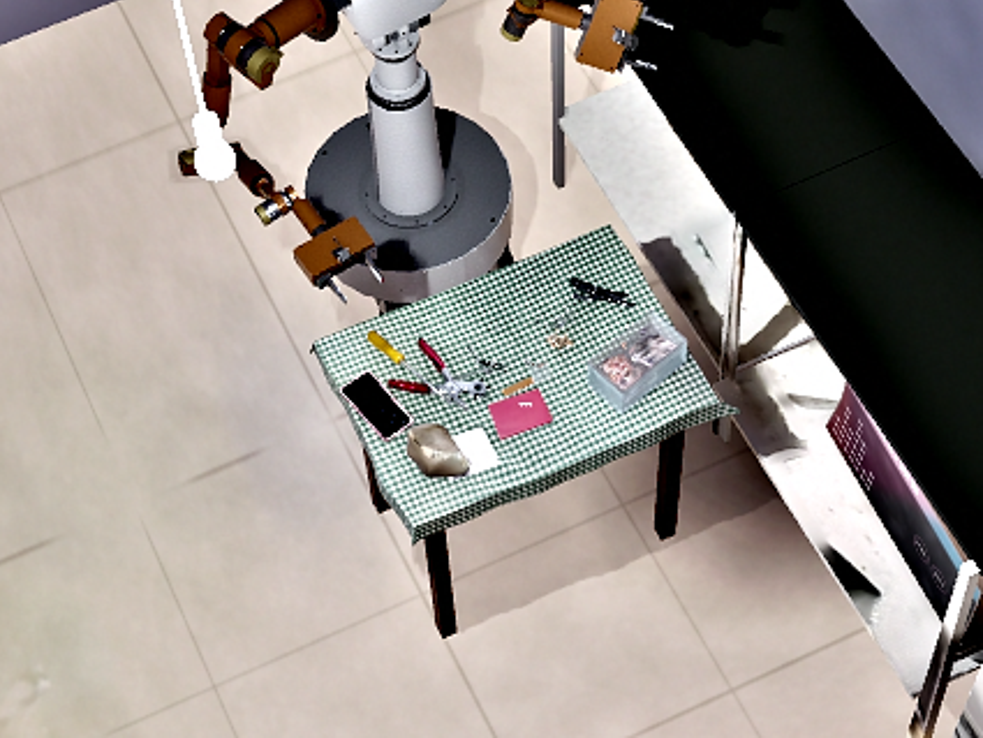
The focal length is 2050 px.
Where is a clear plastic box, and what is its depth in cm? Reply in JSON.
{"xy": [637, 350], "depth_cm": 447.2}
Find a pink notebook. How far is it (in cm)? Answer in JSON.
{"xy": [535, 417], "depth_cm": 450.3}
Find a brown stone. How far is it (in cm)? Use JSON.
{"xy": [429, 454], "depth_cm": 438.2}
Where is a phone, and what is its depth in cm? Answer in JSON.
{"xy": [387, 415], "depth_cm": 452.7}
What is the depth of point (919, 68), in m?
4.53
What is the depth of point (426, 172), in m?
5.17
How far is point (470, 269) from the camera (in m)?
5.28
